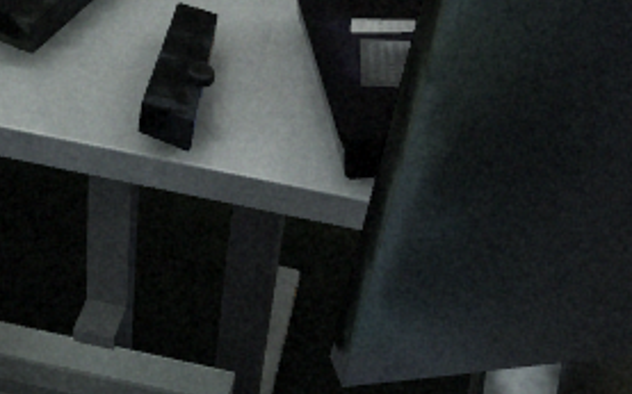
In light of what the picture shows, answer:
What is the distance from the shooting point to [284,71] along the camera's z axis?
824mm

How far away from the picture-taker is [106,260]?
812 millimetres

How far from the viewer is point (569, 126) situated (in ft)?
1.05

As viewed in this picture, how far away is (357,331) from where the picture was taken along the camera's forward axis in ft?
1.14

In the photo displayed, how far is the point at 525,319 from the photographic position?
1.189 feet

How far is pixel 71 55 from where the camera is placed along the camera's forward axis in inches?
31.75

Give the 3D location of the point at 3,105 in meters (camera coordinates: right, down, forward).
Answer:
(-0.203, -0.059, 0.753)

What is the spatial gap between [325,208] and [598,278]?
1.261ft

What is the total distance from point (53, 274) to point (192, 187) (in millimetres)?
1039

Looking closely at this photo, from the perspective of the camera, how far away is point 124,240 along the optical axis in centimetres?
79.7

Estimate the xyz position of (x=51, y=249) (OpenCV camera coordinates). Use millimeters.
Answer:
(-401, 80, 1767)

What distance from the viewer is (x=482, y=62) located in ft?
0.98

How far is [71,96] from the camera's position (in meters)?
0.77

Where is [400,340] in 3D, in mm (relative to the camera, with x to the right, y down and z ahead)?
(25, 42, 353)
